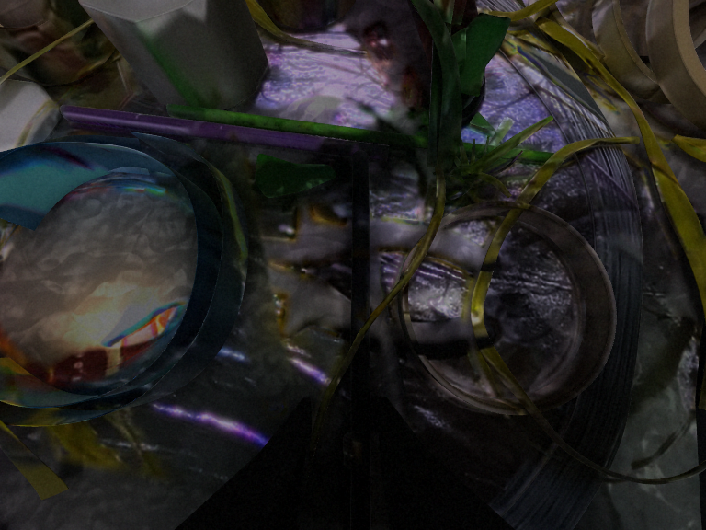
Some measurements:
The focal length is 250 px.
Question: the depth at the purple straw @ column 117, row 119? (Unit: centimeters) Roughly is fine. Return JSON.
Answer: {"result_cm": 12}

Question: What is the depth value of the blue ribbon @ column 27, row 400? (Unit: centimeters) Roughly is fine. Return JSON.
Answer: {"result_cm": 9}

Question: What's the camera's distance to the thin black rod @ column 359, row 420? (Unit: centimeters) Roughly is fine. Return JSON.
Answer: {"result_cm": 10}

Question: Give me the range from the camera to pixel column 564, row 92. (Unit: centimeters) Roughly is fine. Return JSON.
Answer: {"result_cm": 13}

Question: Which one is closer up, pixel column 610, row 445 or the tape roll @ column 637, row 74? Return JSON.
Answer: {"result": "pixel column 610, row 445"}

